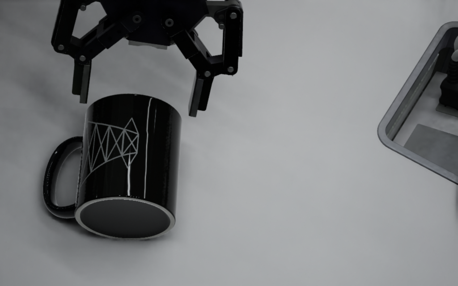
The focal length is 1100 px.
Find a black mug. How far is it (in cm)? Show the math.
Position in the image: (146, 205)
Edge pixels: (107, 237), (116, 94)
Size in the image = √((116 − 107)² + (237 − 94)²) = 143 px
Physical size ≈ 12.1 cm
Distance from the camera = focal length × physical size ÷ size in the image = 1100 × 12.1 ÷ 143 = 93.1 cm
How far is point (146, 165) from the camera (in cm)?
88.3
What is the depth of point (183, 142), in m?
0.986
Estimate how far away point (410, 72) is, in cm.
103.4
